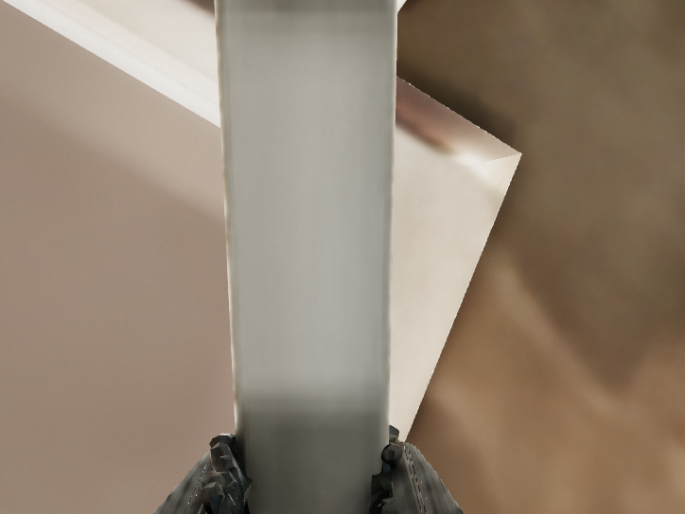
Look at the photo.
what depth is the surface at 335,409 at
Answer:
3.4in.
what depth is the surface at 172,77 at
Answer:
13.3in.
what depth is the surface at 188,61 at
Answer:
13.3in.
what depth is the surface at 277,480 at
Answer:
3.5in.
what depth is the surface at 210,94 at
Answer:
13.4in.
